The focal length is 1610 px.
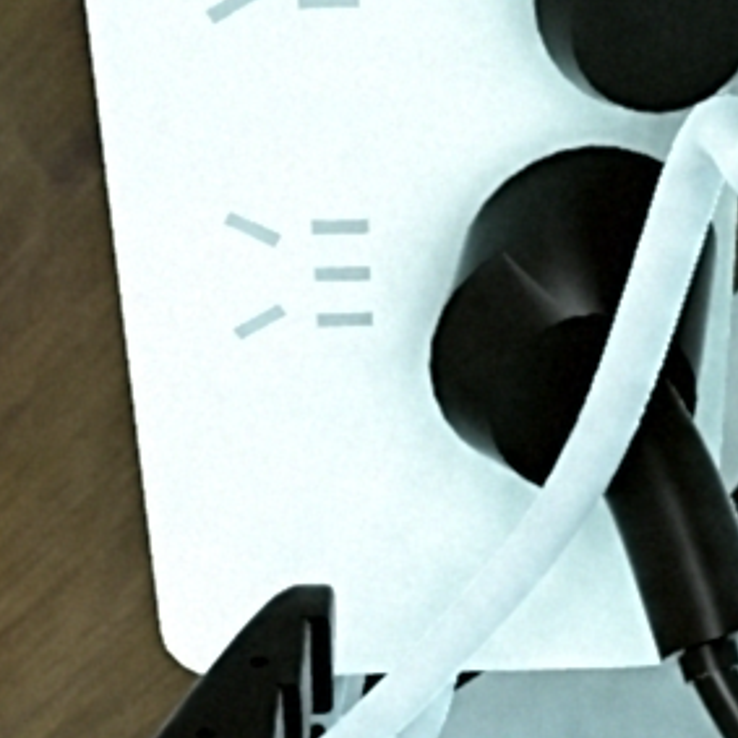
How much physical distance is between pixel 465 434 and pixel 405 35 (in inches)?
1.88

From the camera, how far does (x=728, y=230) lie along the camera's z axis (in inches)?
7.57

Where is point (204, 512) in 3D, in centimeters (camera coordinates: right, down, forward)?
(-2.1, 1.9, 21.5)

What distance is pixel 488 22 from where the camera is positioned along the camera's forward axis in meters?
0.18

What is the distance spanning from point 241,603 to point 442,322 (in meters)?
0.06

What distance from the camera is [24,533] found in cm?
25.1

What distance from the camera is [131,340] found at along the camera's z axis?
20.1cm

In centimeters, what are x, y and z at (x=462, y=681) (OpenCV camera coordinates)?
(1.5, 5.0, 26.2)

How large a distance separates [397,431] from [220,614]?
0.125ft

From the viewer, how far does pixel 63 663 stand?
0.865 ft

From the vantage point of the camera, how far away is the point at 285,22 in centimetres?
18.0

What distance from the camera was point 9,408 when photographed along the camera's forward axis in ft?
0.78

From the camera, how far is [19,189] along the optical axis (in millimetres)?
221

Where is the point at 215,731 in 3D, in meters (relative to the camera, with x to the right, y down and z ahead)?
(-0.012, 0.029, 0.134)

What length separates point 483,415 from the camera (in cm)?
18.8
